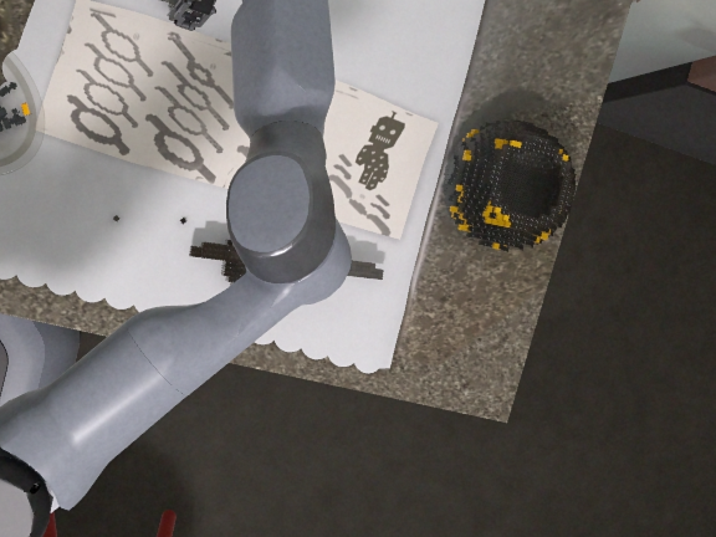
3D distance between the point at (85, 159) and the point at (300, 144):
0.5 meters
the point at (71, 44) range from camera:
1.3 meters
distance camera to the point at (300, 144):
0.9 meters
